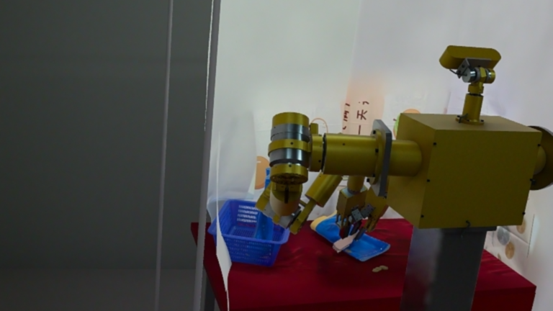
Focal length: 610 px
Say the depth of the blue garden boot located at <363, 251>.
2.21 m.
What is the Euclidean distance between the blue garden boot located at <363, 251> and the pink brush located at <346, 240>?
0.07 m.
In terms of depth, which comes first from the camera: the pink brush located at <346, 240> or the spot at <350, 173>?
The spot at <350, 173>.
Compute the depth of the spot at <367, 227> in camera coordinates.
2.18 m.
how far the spot at <350, 173> from the spot at <291, 140>
0.17 m.
Does the spot at <273, 236> lie farther from the camera than the spot at <515, 222>?
Yes.
